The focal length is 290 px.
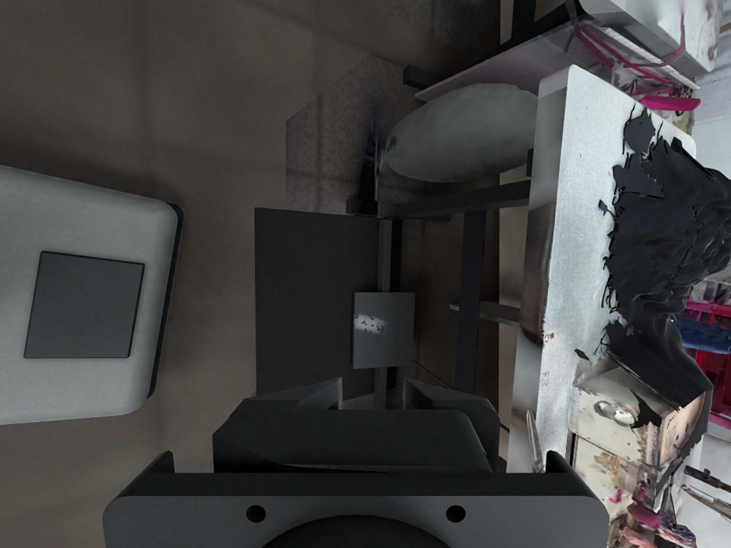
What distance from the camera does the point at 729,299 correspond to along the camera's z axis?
68.2 centimetres

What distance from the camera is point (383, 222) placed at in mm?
1044

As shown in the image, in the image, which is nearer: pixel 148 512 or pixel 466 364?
pixel 148 512

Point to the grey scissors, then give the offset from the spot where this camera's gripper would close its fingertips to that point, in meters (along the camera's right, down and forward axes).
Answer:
(536, 454), offset (0.240, 0.192, 0.237)

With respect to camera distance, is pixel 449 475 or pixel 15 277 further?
pixel 15 277

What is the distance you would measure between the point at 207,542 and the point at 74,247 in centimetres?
74.5

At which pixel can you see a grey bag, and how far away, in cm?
(464, 133), 72.9 cm

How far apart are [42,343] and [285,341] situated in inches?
21.07

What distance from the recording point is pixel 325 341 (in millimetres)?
1052

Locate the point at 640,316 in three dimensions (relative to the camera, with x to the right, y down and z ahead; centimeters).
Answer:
(50.9, 7.8, 50.6)

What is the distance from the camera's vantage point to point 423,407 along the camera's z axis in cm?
10.1

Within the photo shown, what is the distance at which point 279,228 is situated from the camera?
943 millimetres

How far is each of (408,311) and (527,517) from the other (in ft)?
3.374

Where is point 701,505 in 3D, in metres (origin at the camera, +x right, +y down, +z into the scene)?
(0.868, 0.592, 0.697)

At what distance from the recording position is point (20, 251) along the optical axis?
561 millimetres

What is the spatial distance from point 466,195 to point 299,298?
612mm

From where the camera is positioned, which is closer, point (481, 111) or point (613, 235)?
point (613, 235)

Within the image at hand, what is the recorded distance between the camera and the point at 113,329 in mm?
624

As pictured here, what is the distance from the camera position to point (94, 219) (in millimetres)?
600
